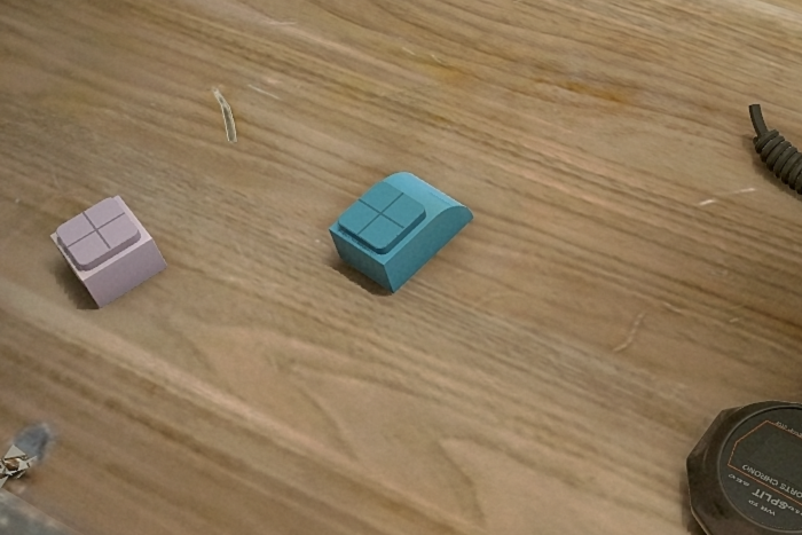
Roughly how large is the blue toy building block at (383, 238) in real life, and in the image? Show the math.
True size ≈ 4.6 cm
Edge pixels: (354, 267), (436, 189)
Size in the image = sqrt((436 - 354)^2 + (267 - 189)^2) = 113 px
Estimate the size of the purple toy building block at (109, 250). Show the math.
True size ≈ 3.7 cm
Edge pixels: (84, 210), (133, 288)
Size in the image = sqrt((133 - 84)^2 + (288 - 210)^2) = 92 px
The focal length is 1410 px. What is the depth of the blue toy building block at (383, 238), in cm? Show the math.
Depth = focal length * true size / size in the image = 1410 * 4.6 / 113 = 57.4 cm
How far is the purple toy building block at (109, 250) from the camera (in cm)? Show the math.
Depth = focal length * true size / size in the image = 1410 * 3.7 / 92 = 56.7 cm
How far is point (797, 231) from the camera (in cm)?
55.9
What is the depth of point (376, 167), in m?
0.605
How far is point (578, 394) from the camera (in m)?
0.523
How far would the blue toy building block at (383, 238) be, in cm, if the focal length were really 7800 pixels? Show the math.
Depth = focal length * true size / size in the image = 7800 * 4.6 / 113 = 317.5 cm
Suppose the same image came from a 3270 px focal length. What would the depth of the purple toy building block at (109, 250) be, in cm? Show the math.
Depth = focal length * true size / size in the image = 3270 * 3.7 / 92 = 131.5 cm
